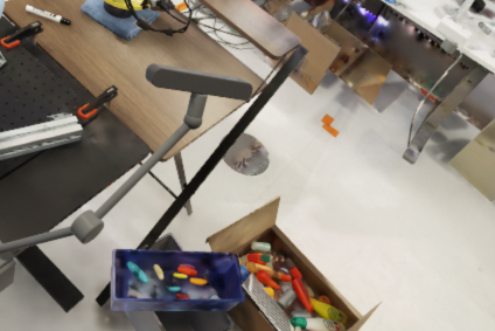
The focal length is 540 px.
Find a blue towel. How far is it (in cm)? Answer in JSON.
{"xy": [90, 8], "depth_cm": 147.8}
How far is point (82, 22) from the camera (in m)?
1.470
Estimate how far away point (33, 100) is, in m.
1.185
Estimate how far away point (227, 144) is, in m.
1.541
